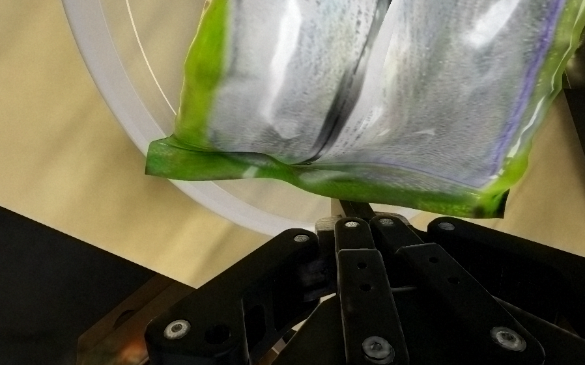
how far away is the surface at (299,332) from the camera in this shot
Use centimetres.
8.4 centimetres
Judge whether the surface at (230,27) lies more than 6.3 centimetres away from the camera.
Yes
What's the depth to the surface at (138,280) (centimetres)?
87.5 centimetres
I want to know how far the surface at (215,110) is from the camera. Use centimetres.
11.6 centimetres
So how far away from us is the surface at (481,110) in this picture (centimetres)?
13.3 centimetres
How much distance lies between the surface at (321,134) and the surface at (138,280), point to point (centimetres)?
88.2 centimetres
